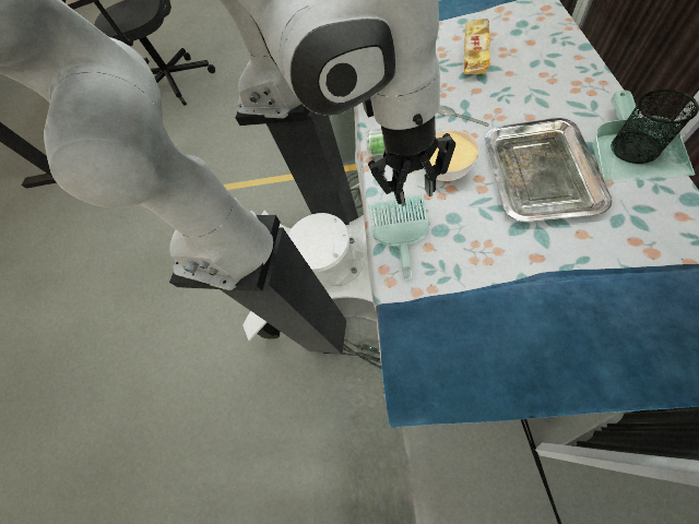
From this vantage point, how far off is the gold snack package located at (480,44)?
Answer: 80.7 cm.
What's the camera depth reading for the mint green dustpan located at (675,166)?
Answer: 60.4 cm.
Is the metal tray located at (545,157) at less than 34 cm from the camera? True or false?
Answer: False.
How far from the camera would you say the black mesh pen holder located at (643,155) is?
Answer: 60.3 cm.
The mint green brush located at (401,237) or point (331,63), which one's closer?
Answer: Point (331,63).
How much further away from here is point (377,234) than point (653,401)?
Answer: 20.1 cm.
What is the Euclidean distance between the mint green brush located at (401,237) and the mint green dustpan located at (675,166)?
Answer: 53.2 cm.
